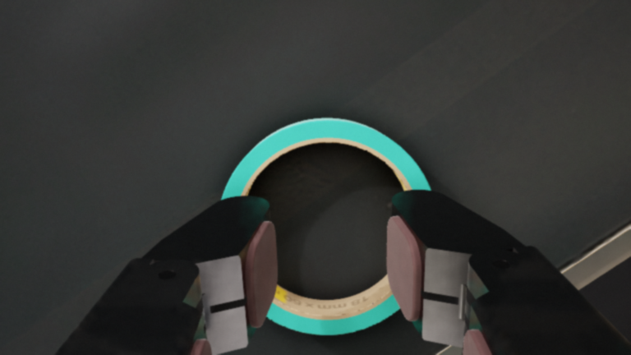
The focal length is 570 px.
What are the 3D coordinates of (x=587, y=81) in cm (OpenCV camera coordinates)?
(12.1, -4.3, 25.6)

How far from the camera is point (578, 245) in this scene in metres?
0.268

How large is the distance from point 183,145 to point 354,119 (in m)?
0.078

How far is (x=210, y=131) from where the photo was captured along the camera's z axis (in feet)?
0.849

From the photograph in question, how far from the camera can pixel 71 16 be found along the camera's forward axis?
251mm

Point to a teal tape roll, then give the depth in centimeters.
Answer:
(269, 149), 24.1 centimeters

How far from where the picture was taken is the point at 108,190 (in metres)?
0.262

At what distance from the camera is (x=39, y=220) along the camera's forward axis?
0.867 ft

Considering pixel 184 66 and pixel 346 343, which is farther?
pixel 346 343

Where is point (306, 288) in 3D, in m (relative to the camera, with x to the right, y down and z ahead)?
(-0.004, 0.052, 0.270)

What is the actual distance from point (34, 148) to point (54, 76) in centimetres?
3.4

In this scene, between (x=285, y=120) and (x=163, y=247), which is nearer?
(x=163, y=247)

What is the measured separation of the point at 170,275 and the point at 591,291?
3.306 ft

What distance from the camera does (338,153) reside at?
0.855 ft

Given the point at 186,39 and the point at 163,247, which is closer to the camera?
the point at 163,247

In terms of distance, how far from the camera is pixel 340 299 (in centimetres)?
27.0

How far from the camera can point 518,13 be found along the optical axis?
0.826 ft
